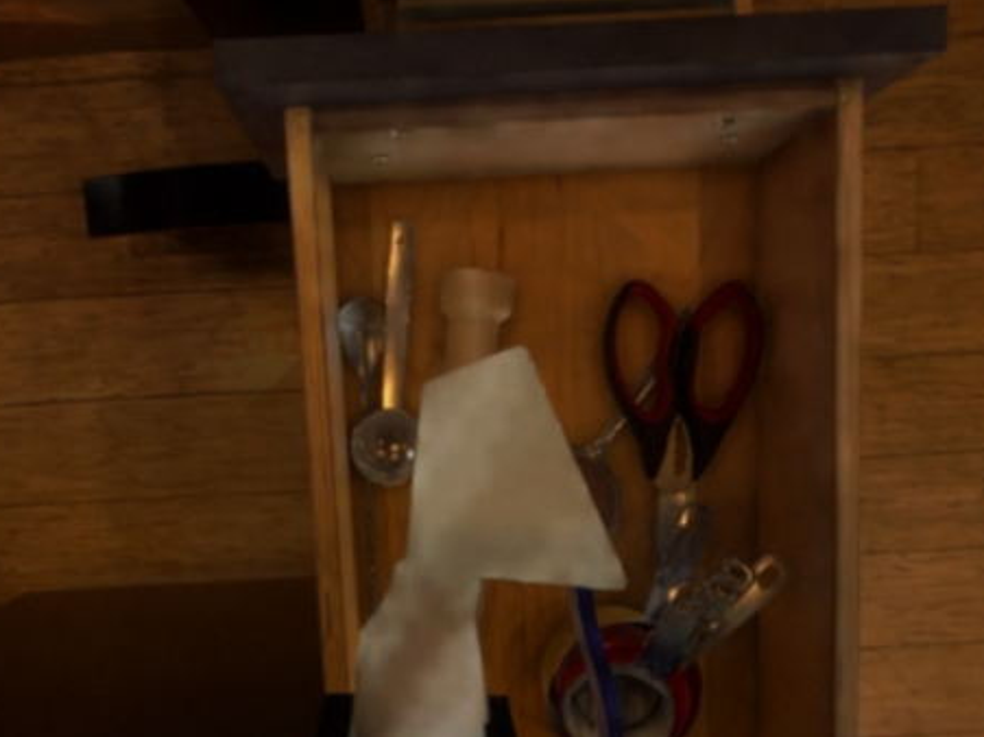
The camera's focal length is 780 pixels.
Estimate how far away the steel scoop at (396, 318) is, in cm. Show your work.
Actual size ≈ 15.0 cm
Edge pixels: (379, 484), (406, 222)
Apparent size = √((406 - 379)² + (484 - 222)²) = 263 px
Distance from the camera = focal length × actual size / apparent size = 780 × 15.0 / 263 = 44.5 cm
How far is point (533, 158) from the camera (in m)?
0.415
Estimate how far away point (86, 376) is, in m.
1.049
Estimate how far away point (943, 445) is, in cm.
108.2
